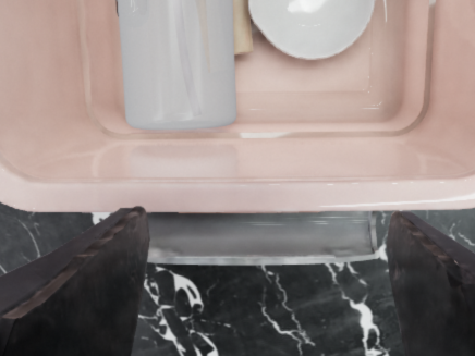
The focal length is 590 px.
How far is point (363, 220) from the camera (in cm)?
25.2
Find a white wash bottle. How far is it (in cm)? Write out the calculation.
Pixel: (162, 91)
Edges: (117, 10), (232, 6)
Span in pixels = √((232 - 117)² + (10 - 6)²) = 115 px
Real span ≈ 5.7 cm
Depth = focal length × real span / span in pixels = 590 × 5.7 / 115 = 29.2 cm
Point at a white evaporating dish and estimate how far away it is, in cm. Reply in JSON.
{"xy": [306, 2], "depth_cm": 33.4}
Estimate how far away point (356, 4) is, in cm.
32.7
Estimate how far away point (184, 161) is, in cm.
25.3
